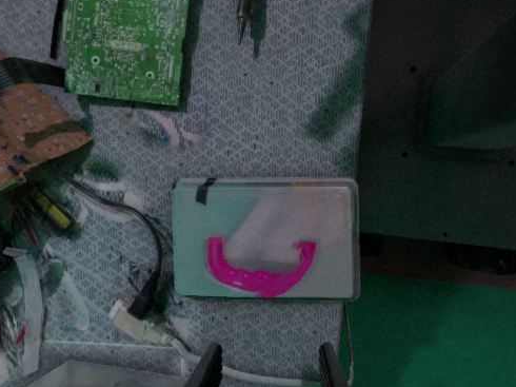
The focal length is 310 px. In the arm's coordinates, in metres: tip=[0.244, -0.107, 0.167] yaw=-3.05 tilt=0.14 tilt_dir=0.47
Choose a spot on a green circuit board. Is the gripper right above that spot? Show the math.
Green circuit board: pixel (140, 57)
Going straight down, the gripper lands at: (289, 299)
Gap right in the picture ≈ -0.141 m
Gap up in the picture ≈ 0.222 m
Picture right, in the arm's axes = (cos(yaw), sin(yaw)) = (cos(-3.05), sin(-3.05)) = (-0.996, -0.091)
Picture up, in the arm's axes = (-sin(yaw), cos(yaw)) = (0.091, -0.996)
Move = gap right × picture right + gap up × picture up = -0.141 × (-0.996, -0.091) + 0.222 × (0.091, -0.996) = (0.161, -0.208) m
Target = tip + move = (0.244, -0.107) + (0.161, -0.208) = (0.405, -0.315) m
Distance to move = √(0.161² + (-0.208)²) = 0.263 m
Lined up (within 0.02 m)? 0.263 ≥ 0.02, so no
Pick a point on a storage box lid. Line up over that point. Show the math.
Storage box lid: pixel (218, 219)
Going straight down, the gripper lands at: (289, 299)
Gap right in the picture ≈ -0.063 m
Gap up in the picture ≈ 0.072 m
Picture right, in the arm's axes = (cos(yaw), sin(yaw)) = (cos(-3.05), sin(-3.05)) = (-0.996, -0.091)
Picture up, in the arm's axes = (-sin(yaw), cos(yaw)) = (0.091, -0.996)
Move = gap right × picture right + gap up × picture up = -0.063 × (-0.996, -0.091) + 0.072 × (0.091, -0.996) = (0.069, -0.066) m
Target = tip + move = (0.244, -0.107) + (0.069, -0.066) = (0.313, -0.173) m
Distance to move = √(0.069² + (-0.066)²) = 0.095 m
Already lined up (within 0.02 m)? 0.095 ≥ 0.02, so no
